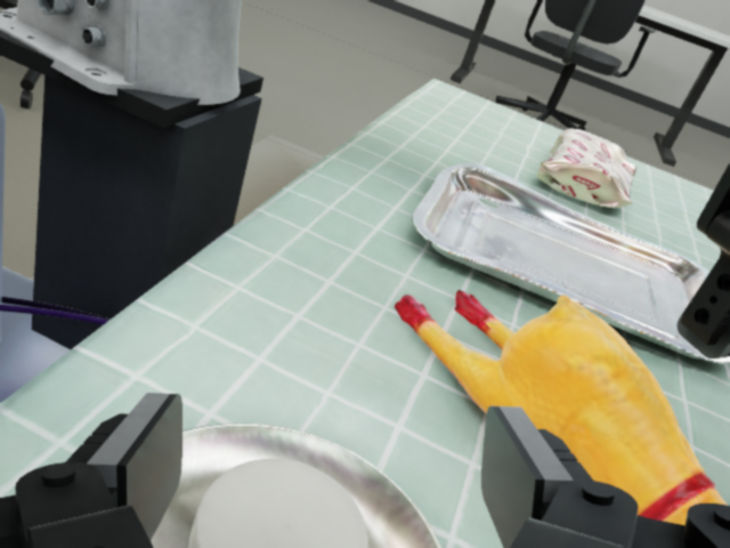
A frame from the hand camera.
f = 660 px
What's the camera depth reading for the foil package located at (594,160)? ~69.4 cm
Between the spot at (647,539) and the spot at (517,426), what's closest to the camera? The spot at (647,539)
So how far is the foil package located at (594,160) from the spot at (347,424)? ~49.0 cm
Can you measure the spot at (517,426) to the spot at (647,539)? ~3.6 cm
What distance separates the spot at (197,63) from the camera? ~56.3 cm
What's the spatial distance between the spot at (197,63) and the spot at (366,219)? ~20.7 cm
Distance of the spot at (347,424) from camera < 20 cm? No
